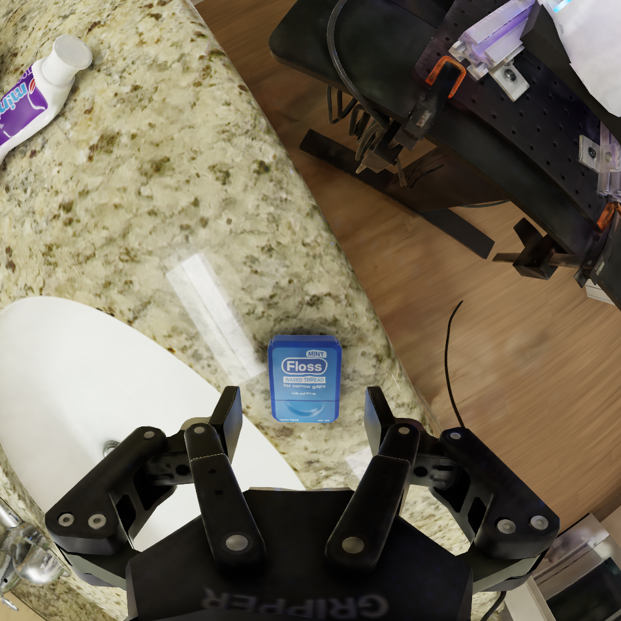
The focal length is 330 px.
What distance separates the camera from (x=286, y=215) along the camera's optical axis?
0.567 ft

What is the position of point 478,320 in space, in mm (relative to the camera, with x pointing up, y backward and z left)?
(-35, -1048, -578)

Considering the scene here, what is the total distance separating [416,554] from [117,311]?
0.652ft

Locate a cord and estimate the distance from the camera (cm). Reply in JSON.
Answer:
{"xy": [336, 10], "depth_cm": 21.1}

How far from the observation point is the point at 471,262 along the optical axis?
1.003 metres

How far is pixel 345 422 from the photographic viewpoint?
20.2 cm

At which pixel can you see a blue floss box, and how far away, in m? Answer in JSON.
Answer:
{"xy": [297, 369], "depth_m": 0.175}

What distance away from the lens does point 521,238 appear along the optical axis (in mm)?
425

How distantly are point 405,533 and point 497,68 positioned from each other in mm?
357

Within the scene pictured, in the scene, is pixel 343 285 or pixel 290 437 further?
pixel 290 437

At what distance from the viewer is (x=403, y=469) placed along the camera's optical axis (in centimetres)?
8.4

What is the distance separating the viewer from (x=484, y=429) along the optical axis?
1155 millimetres

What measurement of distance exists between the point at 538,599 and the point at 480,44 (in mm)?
731

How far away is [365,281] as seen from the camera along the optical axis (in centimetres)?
101.7

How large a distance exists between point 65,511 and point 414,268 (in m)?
1.043

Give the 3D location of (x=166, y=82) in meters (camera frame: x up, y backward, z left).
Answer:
(0.135, -0.152, 0.086)

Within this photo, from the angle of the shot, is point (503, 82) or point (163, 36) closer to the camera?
point (163, 36)

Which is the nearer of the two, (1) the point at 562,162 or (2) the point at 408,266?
(1) the point at 562,162

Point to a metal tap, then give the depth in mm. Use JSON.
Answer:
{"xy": [44, 564], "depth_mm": 179}

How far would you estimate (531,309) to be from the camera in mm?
1041
